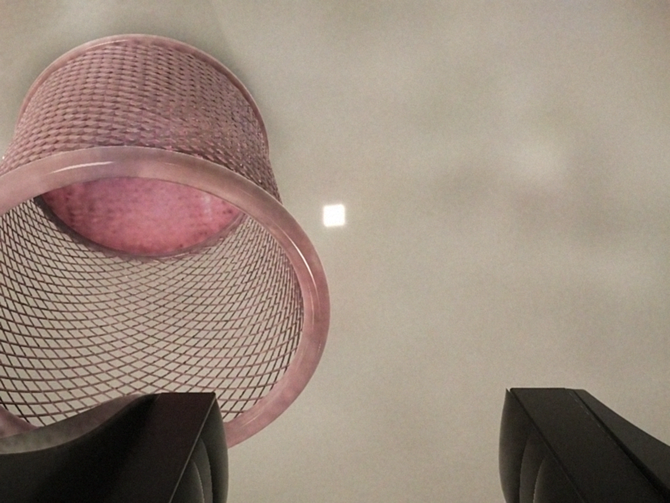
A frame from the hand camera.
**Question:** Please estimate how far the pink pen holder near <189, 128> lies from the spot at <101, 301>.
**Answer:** 82 mm

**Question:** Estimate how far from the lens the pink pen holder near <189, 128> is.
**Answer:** 170 mm

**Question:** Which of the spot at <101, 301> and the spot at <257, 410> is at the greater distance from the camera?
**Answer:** The spot at <101, 301>

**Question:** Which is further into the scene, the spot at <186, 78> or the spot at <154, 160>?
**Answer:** The spot at <186, 78>

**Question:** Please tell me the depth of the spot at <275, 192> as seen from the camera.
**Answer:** 184 mm

